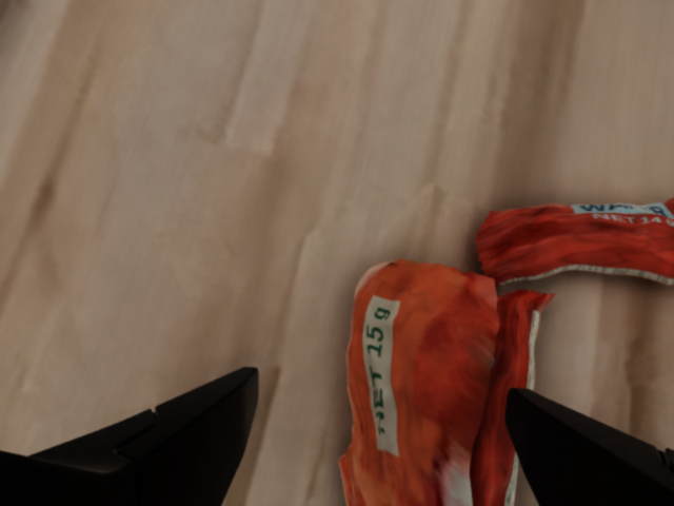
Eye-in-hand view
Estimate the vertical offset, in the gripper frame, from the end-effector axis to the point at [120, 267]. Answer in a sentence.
The gripper's vertical error to the point at [120, 267], expressed in its own frame, is 2.6 cm up.
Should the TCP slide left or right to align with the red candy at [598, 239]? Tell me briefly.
Right, that's it.
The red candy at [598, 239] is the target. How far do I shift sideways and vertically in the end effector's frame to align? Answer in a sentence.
The in-plane displacement from the gripper axis to the red candy at [598, 239] amounts to 7.6 cm to the right and 4.0 cm up.
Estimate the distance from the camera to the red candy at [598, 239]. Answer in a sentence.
I'd estimate 12.4 cm.
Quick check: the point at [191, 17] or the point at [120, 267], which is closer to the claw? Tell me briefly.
Should be the point at [120, 267].
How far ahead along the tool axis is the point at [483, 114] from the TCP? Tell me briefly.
Looks like 6.8 cm.
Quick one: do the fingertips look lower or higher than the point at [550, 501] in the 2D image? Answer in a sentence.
The fingertips are higher in the 2D image.
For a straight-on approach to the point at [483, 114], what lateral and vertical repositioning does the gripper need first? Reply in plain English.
4.8 cm to the right and 8.9 cm up, then it's aligned.
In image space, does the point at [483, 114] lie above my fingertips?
Yes.
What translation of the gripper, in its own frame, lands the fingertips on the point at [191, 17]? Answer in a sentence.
In gripper coordinates, the offset from the fingertips to the point at [191, 17] is 8.2 cm to the left, 13.6 cm up and 8.2 cm forward.
